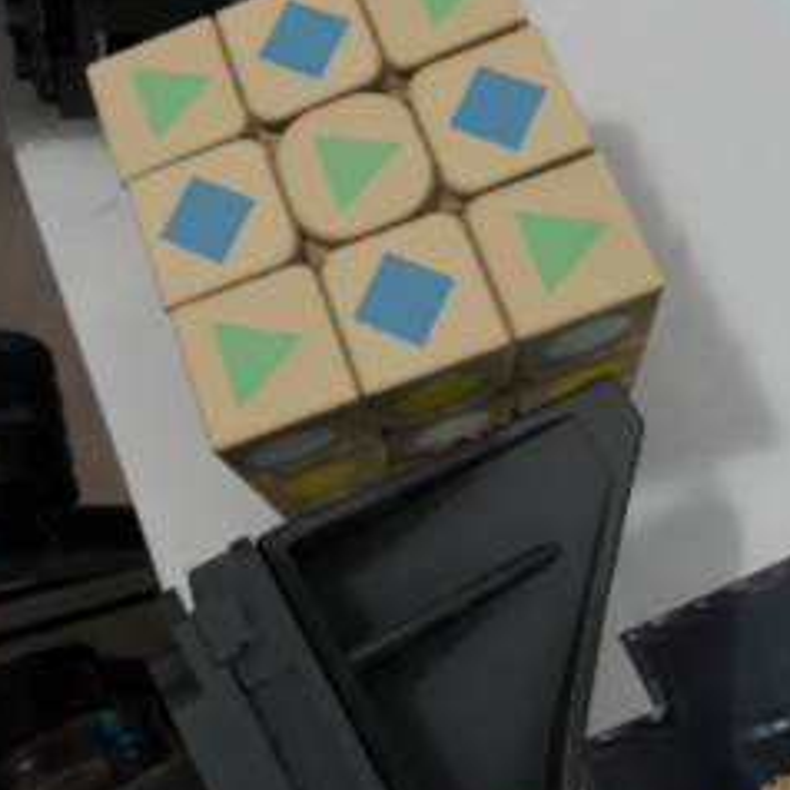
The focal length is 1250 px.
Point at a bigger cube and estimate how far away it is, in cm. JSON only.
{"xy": [409, 141], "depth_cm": 24.1}
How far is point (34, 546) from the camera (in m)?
0.594
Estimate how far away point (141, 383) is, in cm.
33.1
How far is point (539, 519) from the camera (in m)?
0.225
